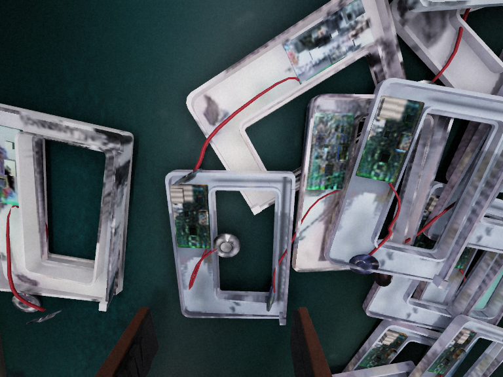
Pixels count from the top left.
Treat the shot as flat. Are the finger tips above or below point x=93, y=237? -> In the shot, the finger tips are below point x=93, y=237.
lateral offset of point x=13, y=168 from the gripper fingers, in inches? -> For point x=13, y=168: 3.6 in to the left.
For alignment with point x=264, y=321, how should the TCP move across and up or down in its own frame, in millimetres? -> The gripper should go 24 mm to the right and 25 mm down.
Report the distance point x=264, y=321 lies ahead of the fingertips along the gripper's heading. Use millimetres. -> Close to 25 mm.
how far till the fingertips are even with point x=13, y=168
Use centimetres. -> 0.8 cm ahead.
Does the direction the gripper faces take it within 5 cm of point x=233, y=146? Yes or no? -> no
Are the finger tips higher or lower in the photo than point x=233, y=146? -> In the photo, the finger tips appear lower than point x=233, y=146.
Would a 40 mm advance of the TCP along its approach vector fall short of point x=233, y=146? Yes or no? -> no
